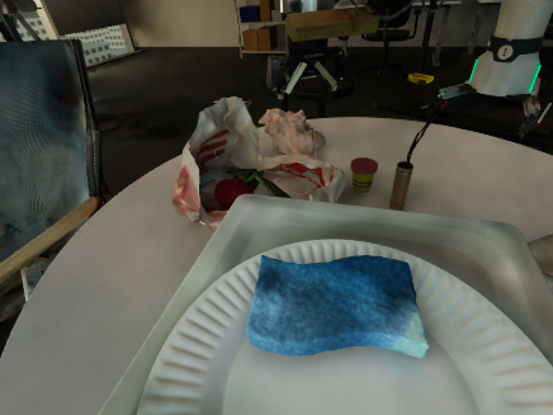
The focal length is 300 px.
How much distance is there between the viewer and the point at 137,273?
0.46 m

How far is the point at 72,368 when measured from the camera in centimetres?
35.7

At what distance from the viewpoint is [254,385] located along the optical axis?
180 mm

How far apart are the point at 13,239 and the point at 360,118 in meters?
1.30

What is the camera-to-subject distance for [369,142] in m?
0.74

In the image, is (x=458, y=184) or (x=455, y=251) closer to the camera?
(x=455, y=251)

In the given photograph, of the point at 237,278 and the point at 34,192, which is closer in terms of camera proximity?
the point at 237,278

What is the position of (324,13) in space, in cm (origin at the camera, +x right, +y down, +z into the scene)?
(7.2, -28.8, 43.1)

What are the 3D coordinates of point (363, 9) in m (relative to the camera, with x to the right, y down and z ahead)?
(0.134, -0.302, 0.443)

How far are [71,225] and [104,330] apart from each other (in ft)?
2.08

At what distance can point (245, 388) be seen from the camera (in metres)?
0.18

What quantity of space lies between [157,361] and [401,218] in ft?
0.74

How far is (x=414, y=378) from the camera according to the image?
0.576 feet

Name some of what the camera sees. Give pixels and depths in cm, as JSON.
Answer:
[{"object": "crumpled bag", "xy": [283, 130], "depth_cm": 69.9}, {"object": "folding chair", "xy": [0, 258], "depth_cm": 106.9}, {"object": "metal cylinder", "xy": [401, 188], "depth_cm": 49.6}]

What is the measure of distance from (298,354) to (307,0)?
48.3 cm

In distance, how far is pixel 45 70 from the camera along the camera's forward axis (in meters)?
0.98

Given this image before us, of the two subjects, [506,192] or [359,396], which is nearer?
[359,396]

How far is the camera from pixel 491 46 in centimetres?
78.6
